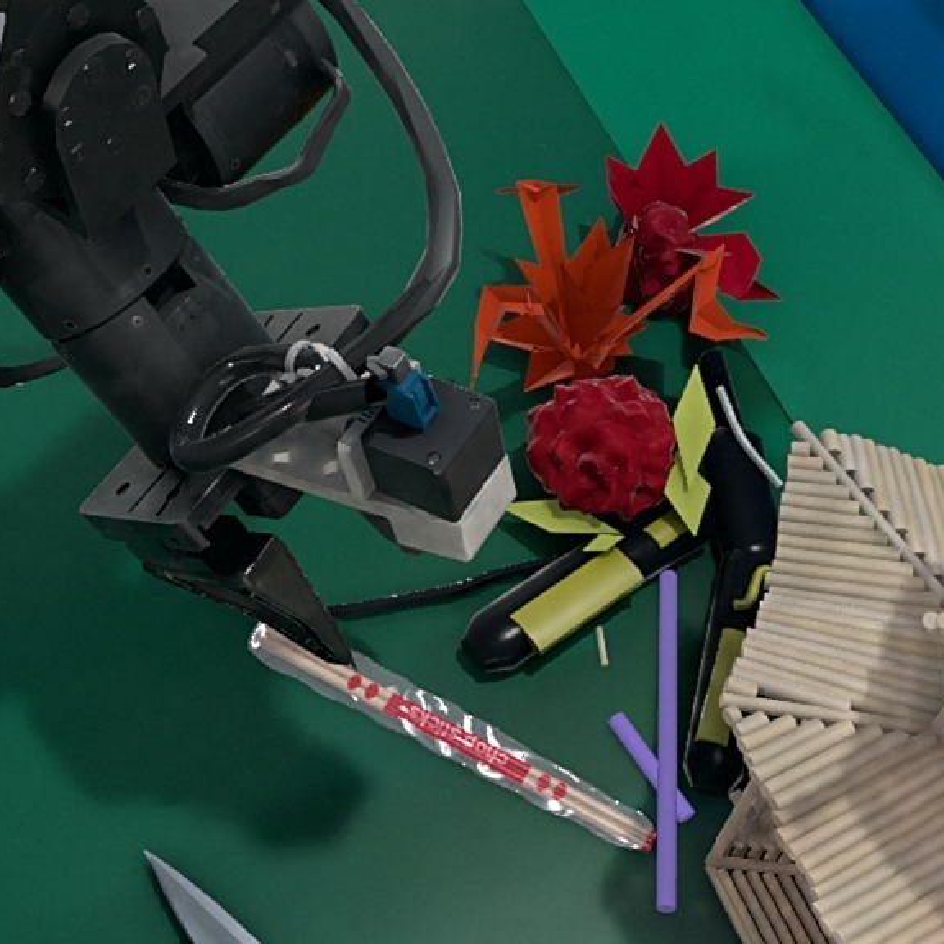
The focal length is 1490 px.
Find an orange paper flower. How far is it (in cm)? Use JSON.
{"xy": [580, 300], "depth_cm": 66.0}
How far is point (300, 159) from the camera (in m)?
0.475
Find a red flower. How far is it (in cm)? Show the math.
Pixel: (597, 454)
Edges: (528, 447), (704, 449)
Span in pixels = sqrt((704 - 528)^2 + (449 - 447)^2) = 176 px
Physical span: about 7.4 cm
Depth = focal length * physical span / span in pixels = 1490 * 7.4 / 176 = 62.6 cm
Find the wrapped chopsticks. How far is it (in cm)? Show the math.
Pixel: (630, 825)
Edges: (443, 755), (465, 712)
Span in pixels = sqrt((465 - 443)^2 + (755 - 712)^2) = 48 px
Physical span: about 2.0 cm
Depth = focal length * physical span / span in pixels = 1490 * 2.0 / 48 = 62.1 cm
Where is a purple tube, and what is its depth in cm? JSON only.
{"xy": [669, 815], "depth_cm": 56.1}
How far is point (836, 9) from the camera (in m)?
0.782
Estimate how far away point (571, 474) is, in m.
0.624
